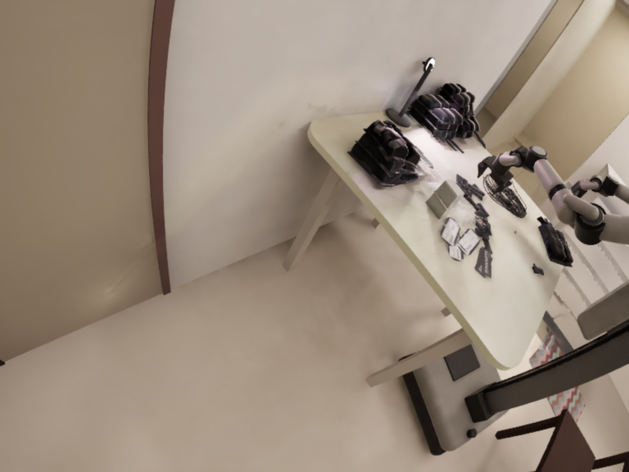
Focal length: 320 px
- Okay, the black bag at (x=558, y=245) versus the pouch at (x=380, y=132): which one's closer to the camera?
- The pouch
- How far away does the spot at (x=434, y=416) sit from the point where this was shot?
- 1.121 metres
- how about the dark stand at (x=396, y=114), is it farther than 2.6 metres from the camera
- Nope
